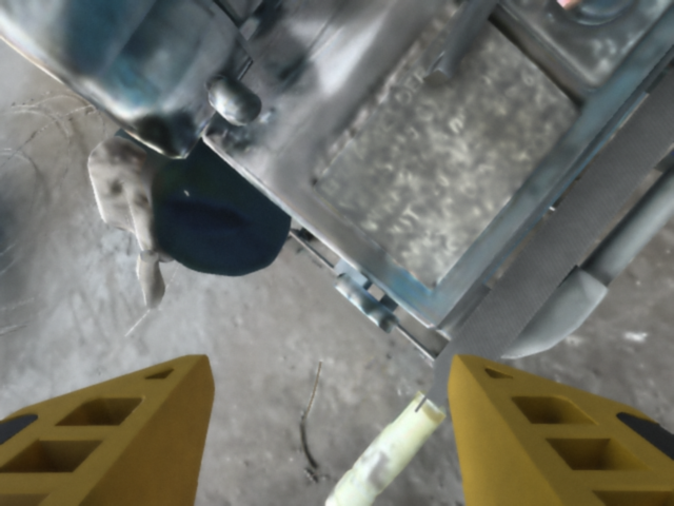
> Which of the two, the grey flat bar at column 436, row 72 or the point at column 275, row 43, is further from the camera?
the point at column 275, row 43
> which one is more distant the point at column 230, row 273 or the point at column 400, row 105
the point at column 230, row 273
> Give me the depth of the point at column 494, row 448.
2.6 in
